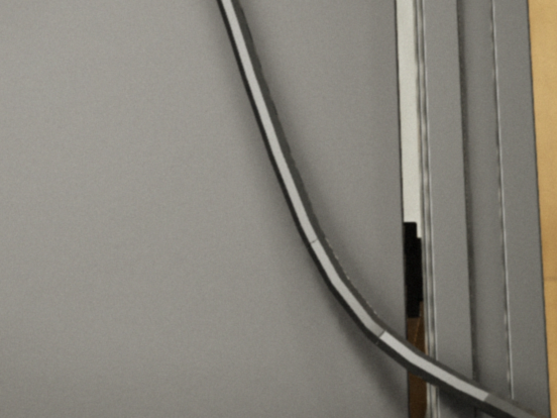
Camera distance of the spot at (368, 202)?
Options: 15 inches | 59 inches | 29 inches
29 inches

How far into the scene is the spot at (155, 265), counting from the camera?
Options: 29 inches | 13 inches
29 inches

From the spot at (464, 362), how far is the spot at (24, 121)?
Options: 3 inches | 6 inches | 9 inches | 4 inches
6 inches

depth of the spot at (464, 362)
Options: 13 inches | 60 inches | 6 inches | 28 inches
28 inches

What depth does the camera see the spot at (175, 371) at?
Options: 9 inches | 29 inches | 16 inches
29 inches

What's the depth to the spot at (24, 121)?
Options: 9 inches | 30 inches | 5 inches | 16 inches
30 inches

